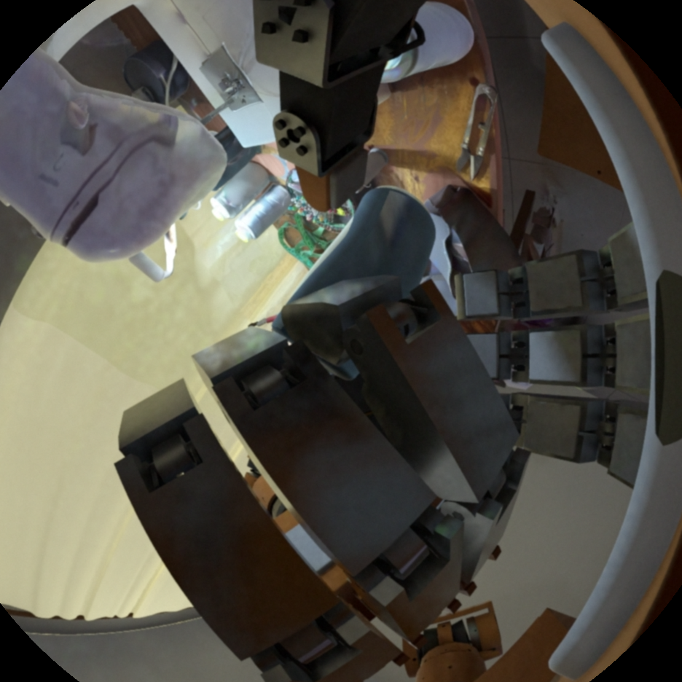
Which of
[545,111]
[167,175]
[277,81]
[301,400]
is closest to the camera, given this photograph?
[301,400]

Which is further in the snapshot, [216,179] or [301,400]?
[216,179]

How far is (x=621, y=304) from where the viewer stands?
84 millimetres

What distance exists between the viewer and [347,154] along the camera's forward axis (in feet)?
0.317

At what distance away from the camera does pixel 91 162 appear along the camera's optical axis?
97mm

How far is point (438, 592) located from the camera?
0.068 meters

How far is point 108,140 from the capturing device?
0.322 feet

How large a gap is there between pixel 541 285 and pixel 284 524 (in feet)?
0.775

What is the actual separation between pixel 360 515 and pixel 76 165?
20.7 centimetres

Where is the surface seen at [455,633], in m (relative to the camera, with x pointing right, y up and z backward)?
(0.184, -0.457, -0.263)

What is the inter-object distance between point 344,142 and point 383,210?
52mm

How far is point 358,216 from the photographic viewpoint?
14.7 centimetres

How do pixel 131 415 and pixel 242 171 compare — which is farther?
pixel 242 171

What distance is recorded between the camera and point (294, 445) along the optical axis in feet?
0.229

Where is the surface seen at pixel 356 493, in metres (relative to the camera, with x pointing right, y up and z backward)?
(0.004, -0.038, -0.066)

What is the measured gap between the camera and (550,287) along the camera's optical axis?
0.406ft

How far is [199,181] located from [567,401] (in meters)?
0.267
